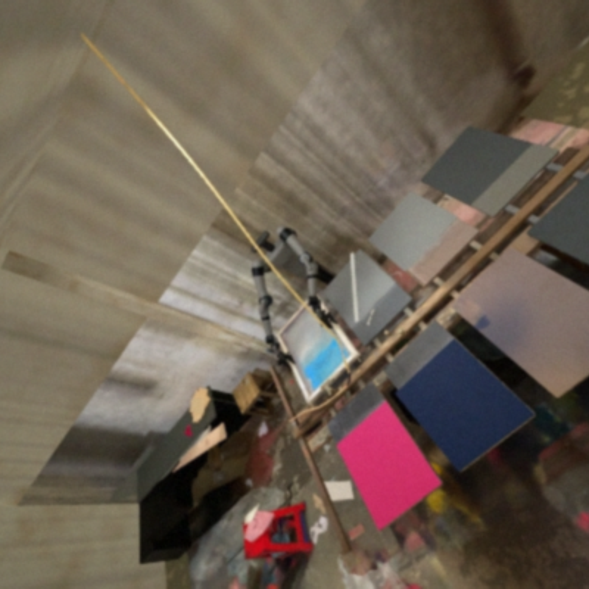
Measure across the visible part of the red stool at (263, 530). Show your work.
Real size ≈ 50.4 cm
Edge pixels: (243, 532), (301, 529)
Size in pixels = √((301 − 243)² + (532 − 529)²) = 58 px
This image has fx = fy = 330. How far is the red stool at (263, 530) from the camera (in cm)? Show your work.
Distance from the camera = focal length × real size ÷ size in pixels = 330 × 50.4 ÷ 58 = 286.8 cm
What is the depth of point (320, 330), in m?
2.379
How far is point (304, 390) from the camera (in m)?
2.245
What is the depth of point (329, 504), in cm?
186.3
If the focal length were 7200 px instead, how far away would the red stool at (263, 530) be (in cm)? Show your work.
Distance from the camera = focal length × real size ÷ size in pixels = 7200 × 50.4 ÷ 58 = 6256.6 cm
